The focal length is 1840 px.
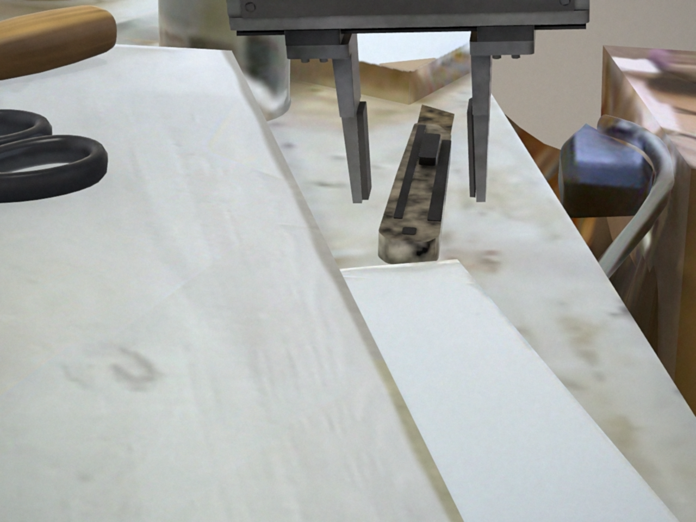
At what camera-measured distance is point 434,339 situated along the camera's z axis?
0.686m

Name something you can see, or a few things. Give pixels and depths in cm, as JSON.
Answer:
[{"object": "black handled scissors", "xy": [18, 137], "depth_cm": 71.3}, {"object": "wooden handled chisel", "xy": [42, 45], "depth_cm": 81.3}]

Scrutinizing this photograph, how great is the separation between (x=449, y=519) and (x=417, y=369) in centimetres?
16.4

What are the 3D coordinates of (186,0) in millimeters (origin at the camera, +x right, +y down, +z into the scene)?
(-79, -128, 903)

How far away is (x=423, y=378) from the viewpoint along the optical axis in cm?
65.6

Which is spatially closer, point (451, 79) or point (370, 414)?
point (370, 414)

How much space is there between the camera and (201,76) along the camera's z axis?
851mm

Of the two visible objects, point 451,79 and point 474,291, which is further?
point 451,79

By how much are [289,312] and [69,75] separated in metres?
0.259

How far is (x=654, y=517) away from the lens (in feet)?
1.876

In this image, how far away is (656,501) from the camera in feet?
1.907

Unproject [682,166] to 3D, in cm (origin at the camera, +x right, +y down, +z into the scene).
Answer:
(34.1, -9.6, 187.5)

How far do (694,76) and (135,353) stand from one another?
5.445ft

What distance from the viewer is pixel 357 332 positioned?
1.994ft

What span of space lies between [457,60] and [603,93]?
125.8 cm

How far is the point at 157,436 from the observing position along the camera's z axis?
0.527 meters

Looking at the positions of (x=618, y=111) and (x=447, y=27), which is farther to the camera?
(x=618, y=111)

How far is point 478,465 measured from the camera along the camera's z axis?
599 millimetres
